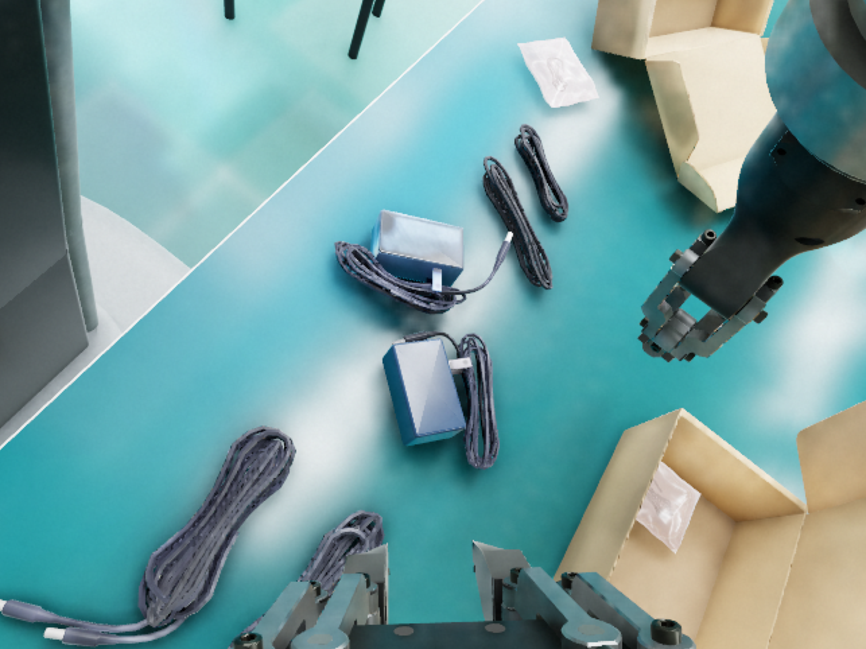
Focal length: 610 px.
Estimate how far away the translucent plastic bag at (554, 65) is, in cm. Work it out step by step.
Real size ≈ 5.9 cm
Endpoints: (541, 40), (575, 103)
Size in the image = √((575 - 541)² + (103 - 40)²) = 72 px
Depth = focal length × real size / size in the image = 610 × 5.9 / 72 = 50.0 cm
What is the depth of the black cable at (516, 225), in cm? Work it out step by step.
Real size ≈ 10.9 cm
Endpoints: (484, 156), (546, 289)
Size in the image = √((546 - 484)² + (289 - 156)²) = 147 px
Depth = focal length × real size / size in the image = 610 × 10.9 / 147 = 45.2 cm
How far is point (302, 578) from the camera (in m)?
0.31
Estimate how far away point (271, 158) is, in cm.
127.2
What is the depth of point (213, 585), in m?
0.30
